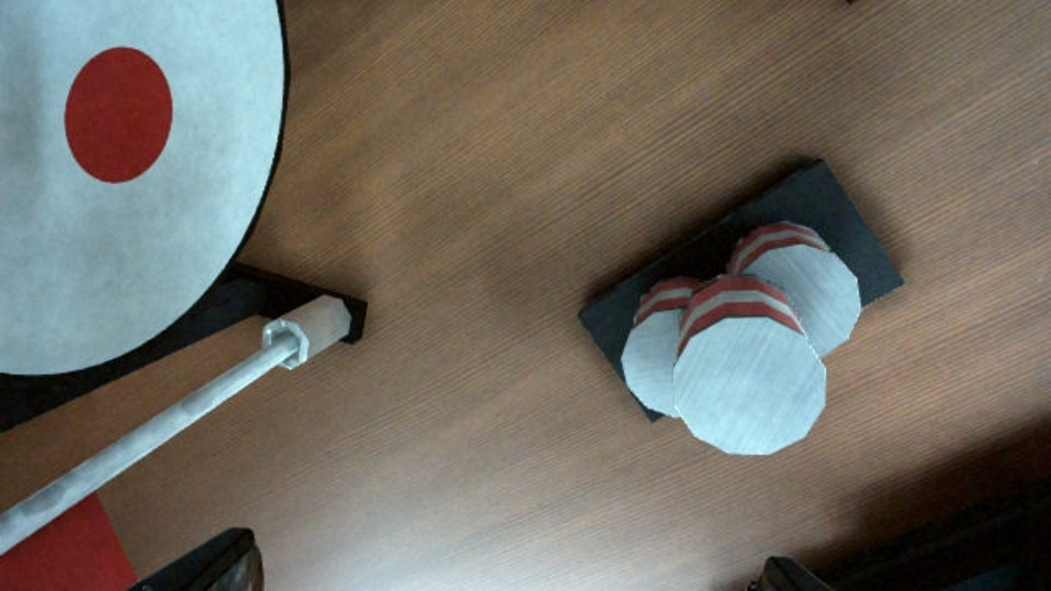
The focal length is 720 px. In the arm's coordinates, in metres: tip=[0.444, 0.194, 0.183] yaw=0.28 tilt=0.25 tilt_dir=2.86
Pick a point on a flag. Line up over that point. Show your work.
Flag: pixel (51, 545)
Where the gripper would land: (644, 245)
Error right in the image ≈ -0.143 m
Error up in the image ≈ -0.065 m
Image right, in the arm's axes = (cos(yaw), sin(yaw)) = (cos(0.28), sin(0.28)) = (0.961, 0.276)
Image up, in the arm's axes = (-sin(yaw), cos(yaw)) = (-0.276, 0.961)
Move = error right × image right + error up × image up = -0.143 × (0.961, 0.276) + (-0.065) × (-0.276, 0.961) = (-0.119, -0.102) m
Target = tip + move = (0.444, 0.194) + (-0.119, -0.102) = (0.325, 0.092) m
Length of the move = √((-0.119)² + (-0.102)²) = 0.157 m
Already lined up (within 0.02 m)? 0.157 ≥ 0.02, so no
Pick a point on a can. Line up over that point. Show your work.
Can: pixel (728, 365)
Where the gripper would land: (644, 245)
Error right in the image ≈ 0.033 m
Error up in the image ≈ -0.008 m
Image right, in the arm's axes = (cos(yaw), sin(yaw)) = (cos(0.28), sin(0.28)) = (0.961, 0.276)
Image up, in the arm's axes = (-sin(yaw), cos(yaw)) = (-0.276, 0.961)
Move = error right × image right + error up × image up = 0.033 × (0.961, 0.276) + (-0.008) × (-0.276, 0.961) = (0.034, 0.001) m
Target = tip + move = (0.444, 0.194) + (0.034, 0.001) = (0.478, 0.195) m
Length of the move = √(0.034² + 0.001²) = 0.034 m
Already lined up (within 0.02 m)? 0.034 ≥ 0.02, so no
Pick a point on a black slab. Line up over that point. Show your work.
Black slab: pixel (808, 192)
Where the gripper would land: (644, 245)
Error right in the image ≈ 0.064 m
Error up in the image ≈ 0.030 m
Image right, in the arm's axes = (cos(yaw), sin(yaw)) = (cos(0.28), sin(0.28)) = (0.961, 0.276)
Image up, in the arm's axes = (-sin(yaw), cos(yaw)) = (-0.276, 0.961)
Move = error right × image right + error up × image up = 0.064 × (0.961, 0.276) + 0.030 × (-0.276, 0.961) = (0.053, 0.046) m
Target = tip + move = (0.444, 0.194) + (0.053, 0.046) = (0.497, 0.240) m
Length of the move = √(0.053² + 0.046²) = 0.070 m
Already lined up (within 0.02 m)? 0.070 ≥ 0.02, so no
